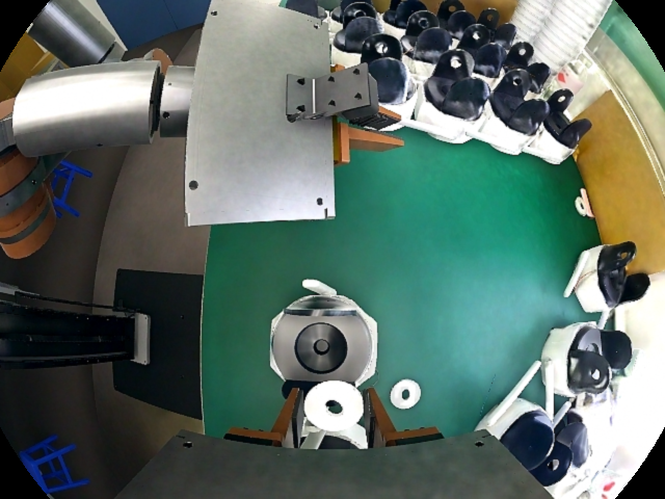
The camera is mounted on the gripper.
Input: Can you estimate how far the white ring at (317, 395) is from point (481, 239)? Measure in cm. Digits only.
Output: 33.1
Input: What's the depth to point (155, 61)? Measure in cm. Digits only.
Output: 8.6
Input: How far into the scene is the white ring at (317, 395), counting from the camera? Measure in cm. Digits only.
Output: 16.1
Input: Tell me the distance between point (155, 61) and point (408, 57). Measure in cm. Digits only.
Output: 46.2
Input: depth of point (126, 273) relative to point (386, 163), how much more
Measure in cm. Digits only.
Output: 34.5
